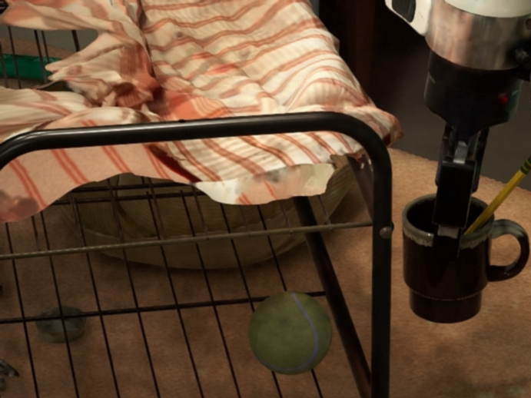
A grasp on the green ball near [299, 345] requires a jaw opening of about 0.06 meters.
